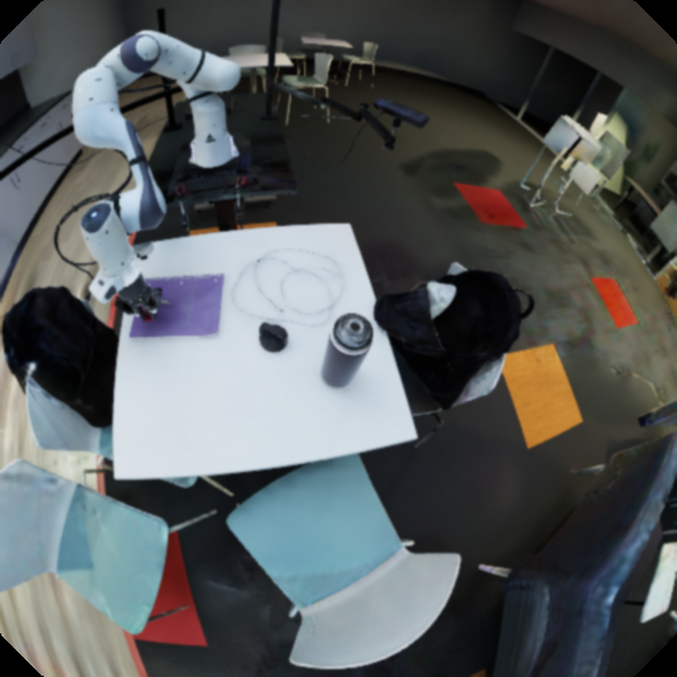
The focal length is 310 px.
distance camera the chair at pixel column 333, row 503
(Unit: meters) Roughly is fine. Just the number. 0.84
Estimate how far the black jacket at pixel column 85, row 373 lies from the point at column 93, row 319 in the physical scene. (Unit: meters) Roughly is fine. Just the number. 0.17
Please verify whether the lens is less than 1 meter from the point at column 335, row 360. yes
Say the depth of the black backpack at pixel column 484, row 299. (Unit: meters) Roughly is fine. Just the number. 0.90
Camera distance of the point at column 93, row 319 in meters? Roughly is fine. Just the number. 0.75
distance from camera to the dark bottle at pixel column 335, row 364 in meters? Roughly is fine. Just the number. 0.63
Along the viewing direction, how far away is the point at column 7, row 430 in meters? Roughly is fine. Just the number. 1.03
